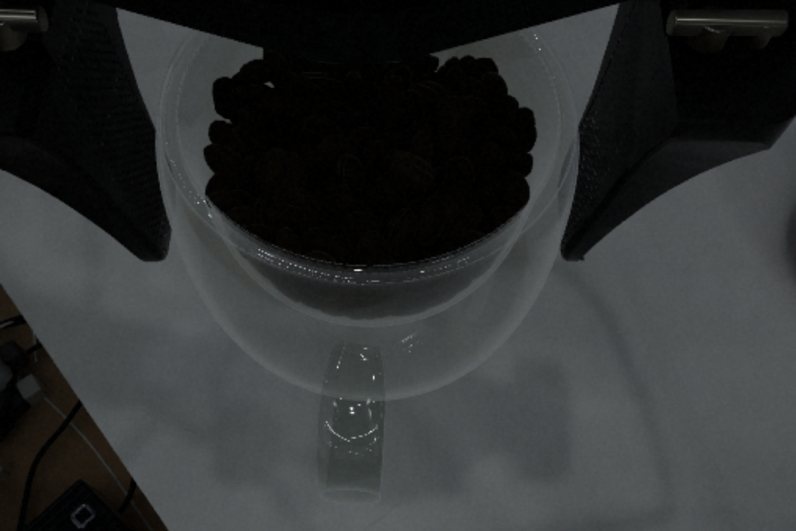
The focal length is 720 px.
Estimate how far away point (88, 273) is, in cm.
37.3
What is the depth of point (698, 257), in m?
0.376
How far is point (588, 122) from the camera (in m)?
0.171
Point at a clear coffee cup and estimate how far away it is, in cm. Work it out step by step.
Pixel: (417, 346)
Edges: (186, 267), (552, 265)
Span in pixels = sqrt((552 - 186)^2 + (267 - 265)^2) = 366 px
True span ≈ 7.9 cm
Distance = focal length * true span / span in pixels = 720 * 7.9 / 366 = 15.5 cm
